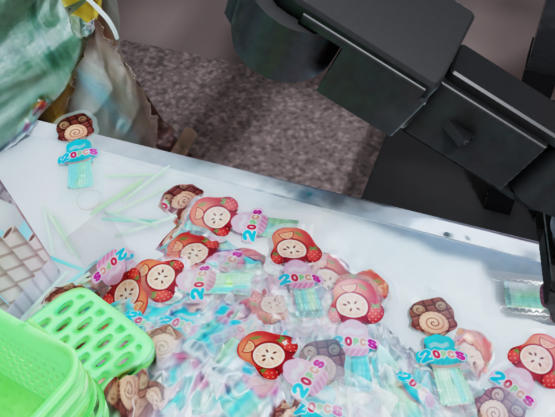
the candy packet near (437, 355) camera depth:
0.708 m
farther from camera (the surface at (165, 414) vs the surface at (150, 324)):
the surface at (150, 324)
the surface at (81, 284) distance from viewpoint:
0.800 m
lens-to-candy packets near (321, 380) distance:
0.662 m
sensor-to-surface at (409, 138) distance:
1.446 m
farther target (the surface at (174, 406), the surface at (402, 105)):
the surface at (174, 406)
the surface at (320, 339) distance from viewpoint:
0.699 m
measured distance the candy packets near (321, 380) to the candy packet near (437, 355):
0.132 m
